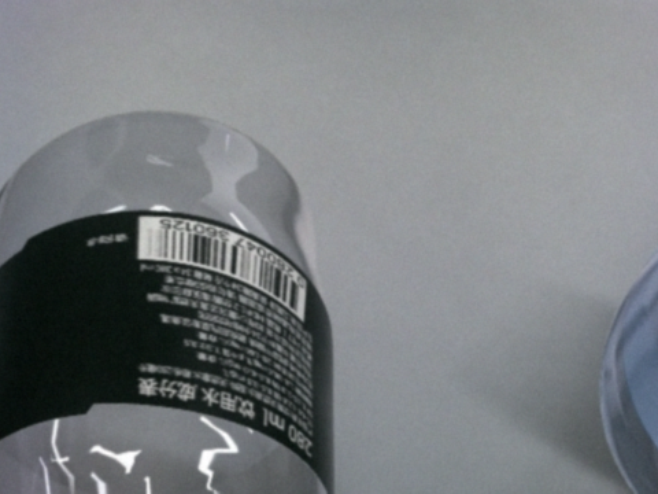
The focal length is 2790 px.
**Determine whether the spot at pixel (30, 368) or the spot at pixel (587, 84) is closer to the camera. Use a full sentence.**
Depth-wise, of the spot at pixel (30, 368) and the spot at pixel (587, 84), the nearer is the spot at pixel (30, 368).

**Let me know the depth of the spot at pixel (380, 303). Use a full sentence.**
Measured from the camera, the spot at pixel (380, 303) is 56.0 centimetres away.

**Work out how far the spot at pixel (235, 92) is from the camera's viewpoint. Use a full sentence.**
The range from the camera to the spot at pixel (235, 92) is 61.8 centimetres.

